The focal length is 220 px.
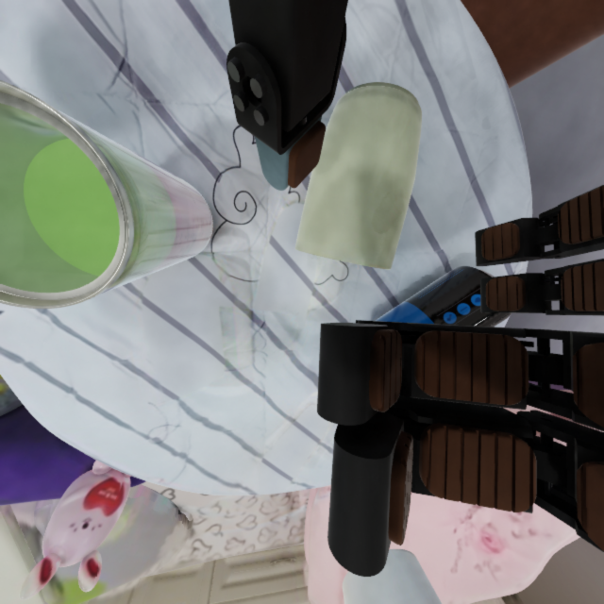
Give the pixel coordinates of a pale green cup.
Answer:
(374, 142)

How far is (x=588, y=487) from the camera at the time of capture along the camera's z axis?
0.154 feet

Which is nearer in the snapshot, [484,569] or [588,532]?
[588,532]

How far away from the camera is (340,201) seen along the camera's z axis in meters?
0.142

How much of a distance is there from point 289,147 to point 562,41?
35.1cm

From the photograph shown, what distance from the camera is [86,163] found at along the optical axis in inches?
4.93

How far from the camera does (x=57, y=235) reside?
0.396 ft

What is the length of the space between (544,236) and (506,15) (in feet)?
0.922

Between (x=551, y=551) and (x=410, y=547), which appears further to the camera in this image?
(x=551, y=551)

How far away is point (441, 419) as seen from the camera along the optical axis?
0.058m

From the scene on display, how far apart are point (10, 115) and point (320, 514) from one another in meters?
0.997

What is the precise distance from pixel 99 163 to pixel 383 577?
0.240 m

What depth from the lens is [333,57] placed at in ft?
0.200

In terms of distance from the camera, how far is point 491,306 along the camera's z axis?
0.118 m

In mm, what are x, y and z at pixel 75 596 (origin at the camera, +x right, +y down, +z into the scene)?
(-699, 908, 676)

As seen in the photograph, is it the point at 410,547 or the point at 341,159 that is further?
the point at 410,547

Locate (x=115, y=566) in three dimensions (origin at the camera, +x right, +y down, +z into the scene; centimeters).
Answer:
(-61.5, 87.4, 72.5)

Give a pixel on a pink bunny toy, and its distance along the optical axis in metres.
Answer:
(98, 508), 0.380 metres

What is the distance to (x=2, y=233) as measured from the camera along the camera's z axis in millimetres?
97
